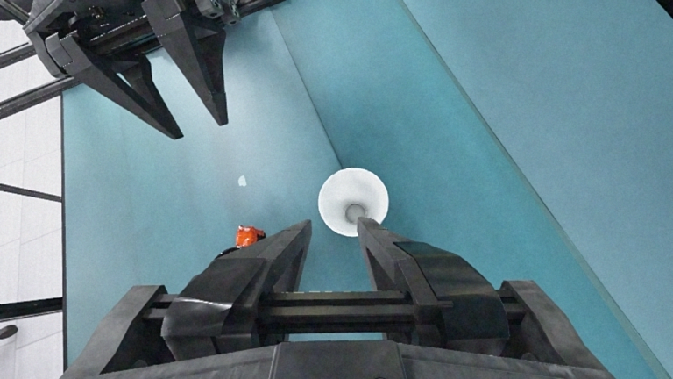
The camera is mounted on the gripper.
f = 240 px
The white cup seen at (353, 179) closer than 20 inches to the lens? Write 1 for yes and 0 for no.
1
What is the depth value of the spot at (512, 91)?
12.4 inches
what is distance of the spot at (609, 56) to the camera
8.5 inches
Tell me whether the spot at (576, 353) is closer to the camera than the spot at (660, 283). Write 1 for yes and 0 for no.
1
For this image, determine the depth of the spot at (175, 152).
16.4 inches
What's the distance to the spot at (424, 120) from the camera position?
15.1 inches
Guess how far the spot at (551, 166) is from the lens.
11.8 inches
